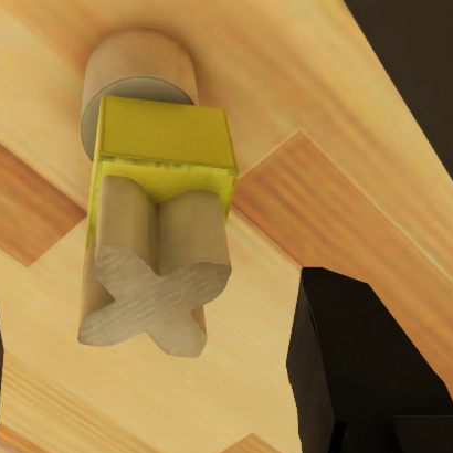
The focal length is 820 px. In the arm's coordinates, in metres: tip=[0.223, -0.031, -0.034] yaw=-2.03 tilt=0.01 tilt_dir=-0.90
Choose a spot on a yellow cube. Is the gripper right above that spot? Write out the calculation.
Yellow cube: pixel (139, 141)
Spot straight below the gripper: (145, 299)
Offset right in the picture ≈ -0.001 m
Offset up in the picture ≈ 0.015 m
Picture right, in the arm's axes = (cos(yaw), sin(yaw)) = (cos(-2.03), sin(-2.03)) = (-0.443, -0.896)
Picture up, in the arm's axes = (-sin(yaw), cos(yaw)) = (0.896, -0.443)
Move = offset right · picture right + offset up · picture up = -0.001 · (-0.443, -0.896) + 0.015 · (0.896, -0.443) = (0.014, -0.006) m
Target = tip + move = (0.223, -0.031) + (0.014, -0.006) = (0.237, -0.037) m
Length of the move = √(0.014² + (-0.006)²) = 0.015 m
Lined up (within 0.02 m)? 0.015 < 0.02, so yes
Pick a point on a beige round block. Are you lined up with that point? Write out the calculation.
Beige round block: pixel (129, 50)
Spot straight below the gripper: (145, 299)
Offset right in the picture ≈ -0.003 m
Offset up in the picture ≈ 0.020 m
Picture right, in the arm's axes = (cos(yaw), sin(yaw)) = (cos(-2.03), sin(-2.03)) = (-0.443, -0.896)
Picture up, in the arm's axes = (-sin(yaw), cos(yaw)) = (0.896, -0.443)
Move = offset right · picture right + offset up · picture up = -0.003 · (-0.443, -0.896) + 0.020 · (0.896, -0.443) = (0.019, -0.006) m
Target = tip + move = (0.223, -0.031) + (0.019, -0.006) = (0.242, -0.037) m
Length of the move = √(0.019² + (-0.006)²) = 0.01992 m
Lined up (within 0.02 m)? 0.01992 < 0.02, so yes
